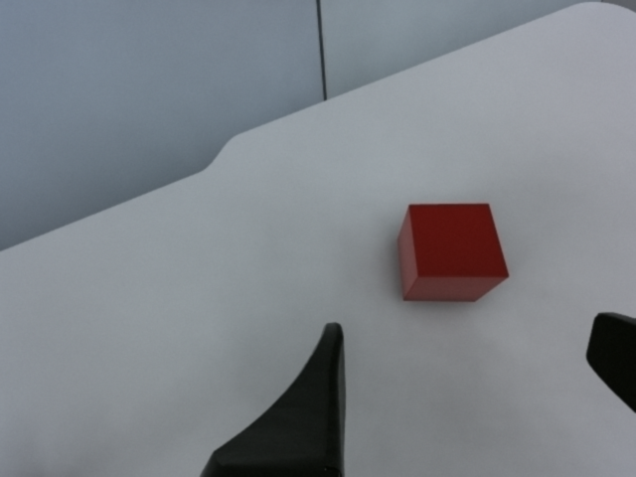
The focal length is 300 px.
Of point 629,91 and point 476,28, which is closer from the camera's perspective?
point 629,91

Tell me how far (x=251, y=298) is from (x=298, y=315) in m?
0.04

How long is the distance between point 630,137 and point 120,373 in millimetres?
432

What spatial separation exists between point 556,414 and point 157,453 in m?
0.23

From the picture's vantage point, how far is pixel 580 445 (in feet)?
0.53

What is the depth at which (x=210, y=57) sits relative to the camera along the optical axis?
0.23m

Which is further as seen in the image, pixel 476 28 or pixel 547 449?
pixel 476 28

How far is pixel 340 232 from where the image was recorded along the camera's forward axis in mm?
231

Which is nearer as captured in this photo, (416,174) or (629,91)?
(416,174)

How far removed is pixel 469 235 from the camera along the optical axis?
17.0cm

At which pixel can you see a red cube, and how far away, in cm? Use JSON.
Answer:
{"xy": [456, 246], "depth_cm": 16.7}

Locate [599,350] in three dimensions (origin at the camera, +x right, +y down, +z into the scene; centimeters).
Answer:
(9.8, 3.9, 10.5)

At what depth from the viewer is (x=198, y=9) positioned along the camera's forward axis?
206mm

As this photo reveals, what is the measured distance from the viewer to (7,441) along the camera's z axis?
0.18m

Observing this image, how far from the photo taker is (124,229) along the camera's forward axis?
24.6cm

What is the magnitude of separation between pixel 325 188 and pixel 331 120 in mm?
80

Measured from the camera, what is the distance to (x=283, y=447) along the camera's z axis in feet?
0.16

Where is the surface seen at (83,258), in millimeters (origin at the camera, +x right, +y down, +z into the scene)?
(-183, 16, 235)
